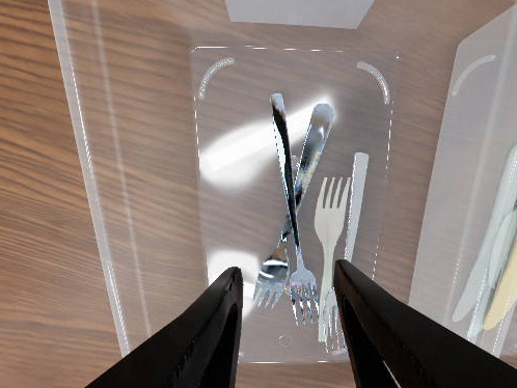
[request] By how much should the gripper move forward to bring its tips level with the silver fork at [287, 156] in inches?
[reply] 4.3 inches
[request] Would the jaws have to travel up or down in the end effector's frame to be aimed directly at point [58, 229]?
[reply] down
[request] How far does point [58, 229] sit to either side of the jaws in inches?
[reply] left 7.6 inches
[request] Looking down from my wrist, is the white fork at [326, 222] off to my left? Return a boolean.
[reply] false
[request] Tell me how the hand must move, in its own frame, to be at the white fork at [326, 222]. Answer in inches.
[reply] right 1.6 inches, down 1.4 inches, forward 4.1 inches
